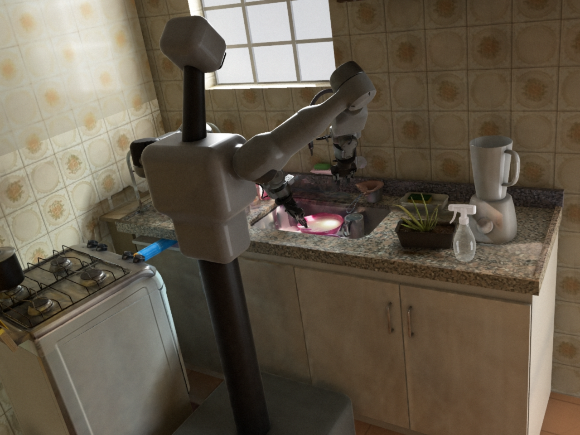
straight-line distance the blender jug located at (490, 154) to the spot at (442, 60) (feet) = 1.6
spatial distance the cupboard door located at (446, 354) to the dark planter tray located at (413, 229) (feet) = 1.5
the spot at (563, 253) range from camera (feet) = 7.2
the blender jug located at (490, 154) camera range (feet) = 6.0
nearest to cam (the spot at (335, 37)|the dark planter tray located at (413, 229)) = dark planter tray located at (413, 229)
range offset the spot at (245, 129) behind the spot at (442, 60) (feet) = 2.0
